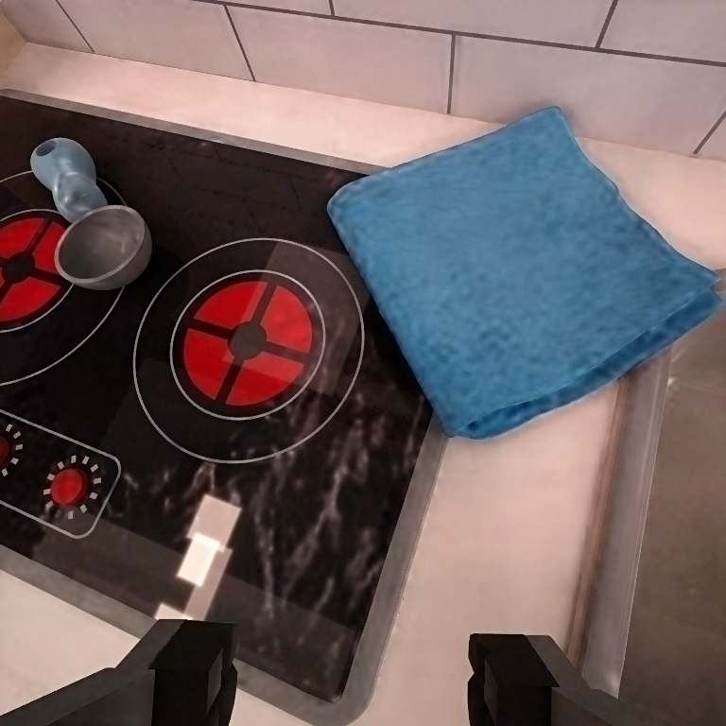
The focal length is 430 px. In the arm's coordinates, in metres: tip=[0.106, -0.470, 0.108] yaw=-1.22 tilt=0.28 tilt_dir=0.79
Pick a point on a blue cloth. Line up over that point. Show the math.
Blue cloth: pixel (523, 233)
Where the gripper would land: (374, 605)
Error right in the picture ≈ 0.050 m
Error up in the picture ≈ 0.125 m
Picture right, in the arm's axes = (cos(yaw), sin(yaw)) = (cos(-1.22), sin(-1.22)) = (0.344, -0.939)
Picture up, in the arm's axes = (-sin(yaw), cos(yaw)) = (0.939, 0.344)
Move = error right × picture right + error up × picture up = 0.050 × (0.344, -0.939) + 0.125 × (0.939, 0.344) = (0.135, -0.004) m
Goal = tip + move = (0.106, -0.470) + (0.135, -0.004) = (0.241, -0.474) m
Distance to move = √(0.135² + (-0.004)²) = 0.135 m
Lined up before the move (within 0.02 m)? 0.135 ≥ 0.02, so no
